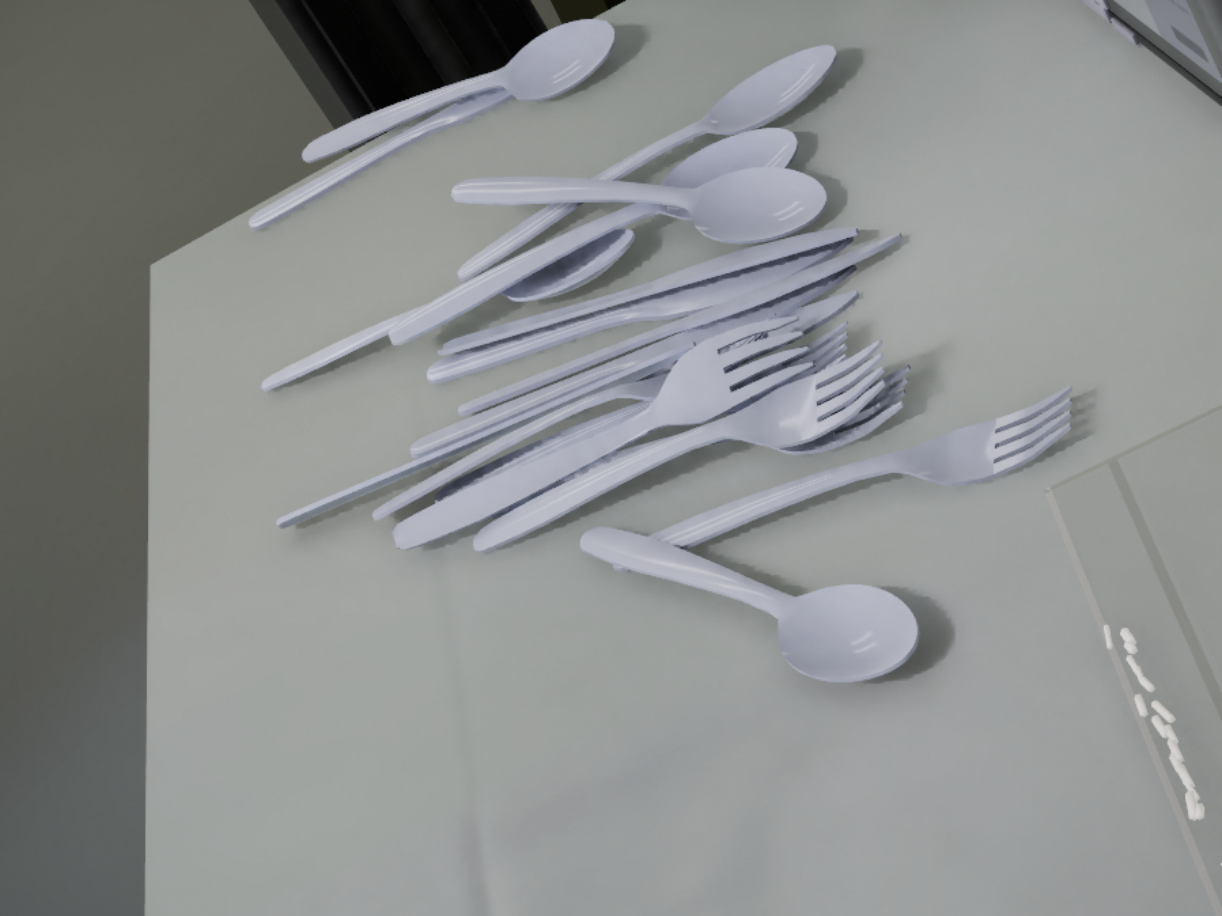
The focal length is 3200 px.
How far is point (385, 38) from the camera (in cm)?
148.8
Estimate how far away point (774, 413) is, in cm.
93.7
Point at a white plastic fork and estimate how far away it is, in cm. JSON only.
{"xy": [688, 382], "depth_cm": 95.0}
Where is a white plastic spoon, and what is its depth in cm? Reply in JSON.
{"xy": [736, 199], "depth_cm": 104.2}
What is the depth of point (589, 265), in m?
1.07
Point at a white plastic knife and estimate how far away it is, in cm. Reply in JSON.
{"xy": [646, 339], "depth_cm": 101.0}
